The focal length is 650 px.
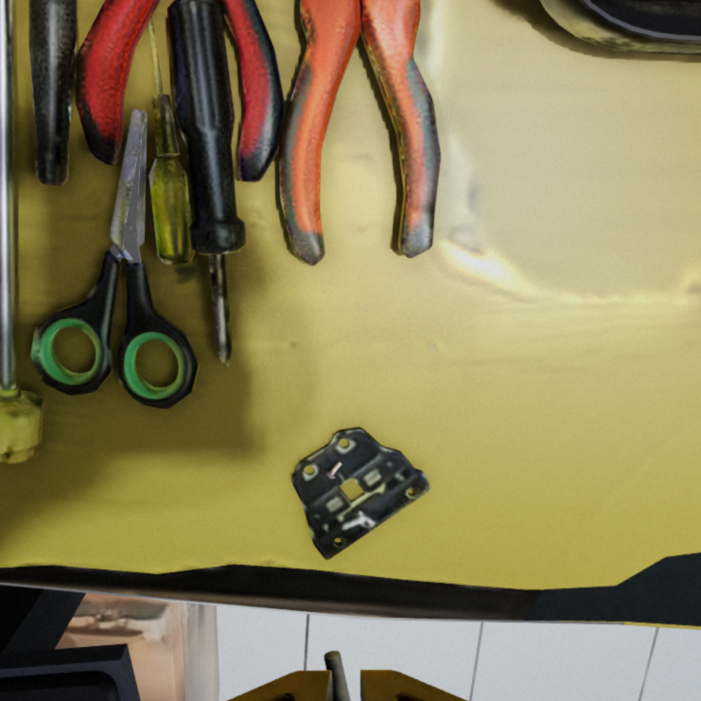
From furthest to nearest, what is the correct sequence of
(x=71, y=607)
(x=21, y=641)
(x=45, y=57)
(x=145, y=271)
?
(x=71, y=607) → (x=21, y=641) → (x=145, y=271) → (x=45, y=57)

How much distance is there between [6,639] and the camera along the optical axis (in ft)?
1.19

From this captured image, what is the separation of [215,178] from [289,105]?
4.0cm

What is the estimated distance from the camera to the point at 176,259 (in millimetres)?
263

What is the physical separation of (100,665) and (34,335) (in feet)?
0.56

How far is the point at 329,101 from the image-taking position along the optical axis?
251 millimetres

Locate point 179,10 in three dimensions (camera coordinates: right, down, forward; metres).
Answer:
(-0.061, -0.121, 0.234)

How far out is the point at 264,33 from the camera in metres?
0.24

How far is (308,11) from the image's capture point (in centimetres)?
24.2

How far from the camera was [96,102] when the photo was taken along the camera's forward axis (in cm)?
24.8

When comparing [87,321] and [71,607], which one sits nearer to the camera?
[87,321]

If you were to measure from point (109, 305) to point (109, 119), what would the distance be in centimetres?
7.4

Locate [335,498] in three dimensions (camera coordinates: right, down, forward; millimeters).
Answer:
(-7, 70, 306)

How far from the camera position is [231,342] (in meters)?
0.28

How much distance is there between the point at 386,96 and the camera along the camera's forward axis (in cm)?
25.3

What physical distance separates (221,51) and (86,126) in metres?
0.06

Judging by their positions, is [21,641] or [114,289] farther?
[21,641]
